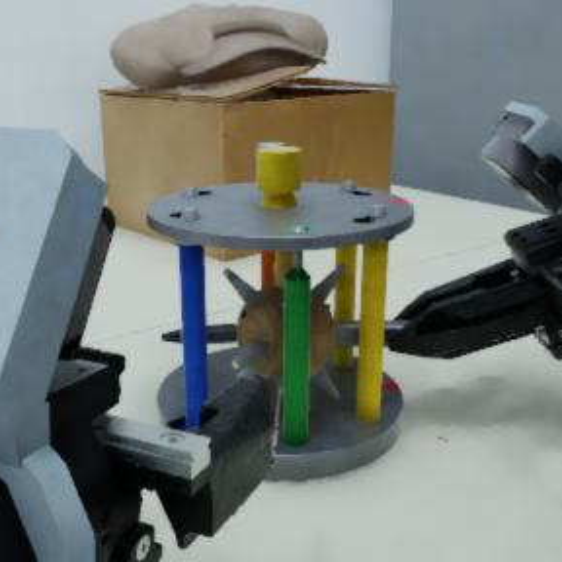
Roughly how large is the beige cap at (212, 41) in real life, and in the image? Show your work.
True size: about 22.8 cm
Edge pixels: (111, 57), (321, 25)
Size in pixels = sqrt((321 - 111)^2 + (57 - 25)^2) = 212 px
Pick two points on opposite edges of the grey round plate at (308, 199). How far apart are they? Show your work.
True size: about 13.0 cm
Edge pixels: (156, 199), (405, 199)
Size in pixels = 405 - 156 = 249 px
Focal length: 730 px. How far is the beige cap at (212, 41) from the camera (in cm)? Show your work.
Distance = focal length * true size / size in pixels = 730 * 22.8 / 212 = 78.5 cm
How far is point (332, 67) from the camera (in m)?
1.102
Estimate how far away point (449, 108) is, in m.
1.041
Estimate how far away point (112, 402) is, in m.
0.179
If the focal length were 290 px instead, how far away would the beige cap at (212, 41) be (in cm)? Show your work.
Distance = focal length * true size / size in pixels = 290 * 22.8 / 212 = 31.2 cm
